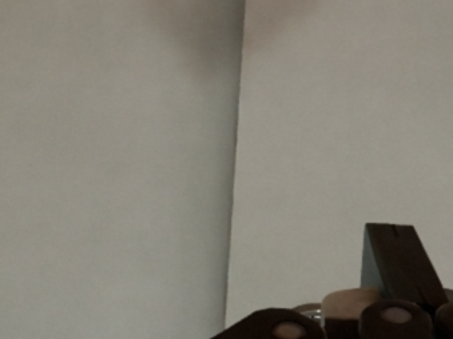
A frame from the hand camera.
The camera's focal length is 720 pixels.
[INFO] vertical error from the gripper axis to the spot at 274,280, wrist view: 13.5 centimetres down.
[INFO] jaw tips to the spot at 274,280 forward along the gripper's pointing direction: 24.8 centimetres.
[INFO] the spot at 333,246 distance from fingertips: 29.7 centimetres.
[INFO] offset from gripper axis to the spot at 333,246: 1.7 centimetres to the right, 12.2 centimetres down.
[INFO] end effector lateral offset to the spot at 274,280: 2.1 centimetres to the left.
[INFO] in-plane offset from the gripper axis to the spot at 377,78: 6.0 centimetres to the right, 3.8 centimetres down.
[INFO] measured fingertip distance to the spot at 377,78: 39.8 centimetres.
